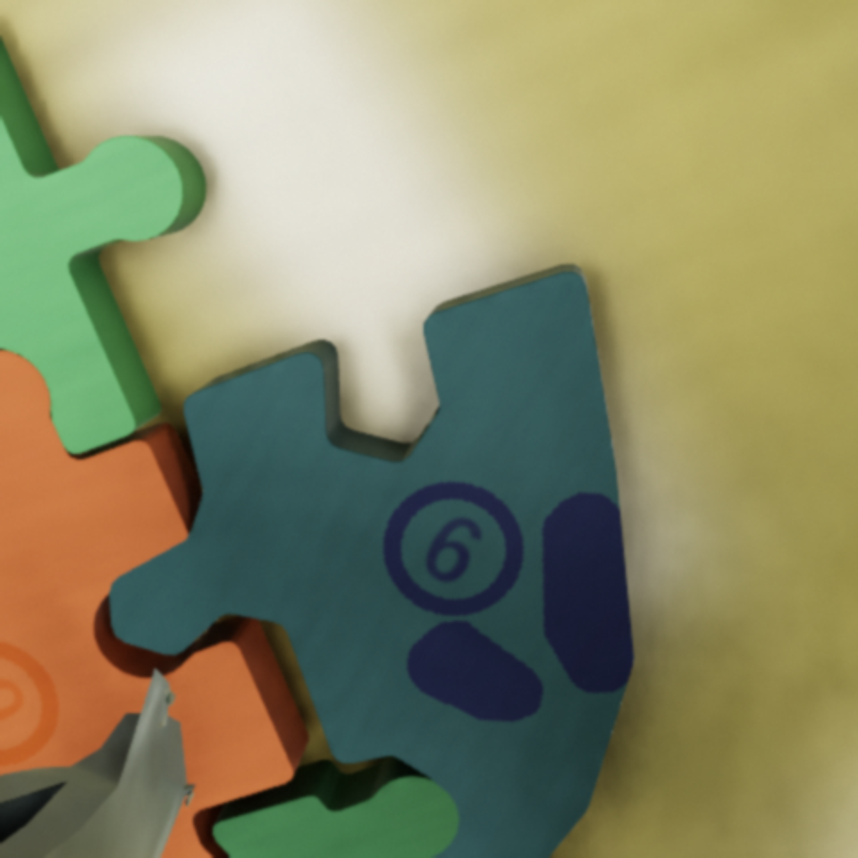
fingertips to the point at [100, 122]: Left: 4.1 cm / up: 2.3 cm / forward: 3.3 cm.
fingertip aim correction toward the point at [422, 735]: Left: 1.8 cm / down: 2.1 cm.
the point at [49, 696] horizontal offset from tool tip: Left: 4.6 cm.
gripper-frame up/down to the point at [49, 696]: Down: 1.8 cm.
forward gap from the gripper tips along the gripper's axis to the point at [422, 735]: 2.0 cm.
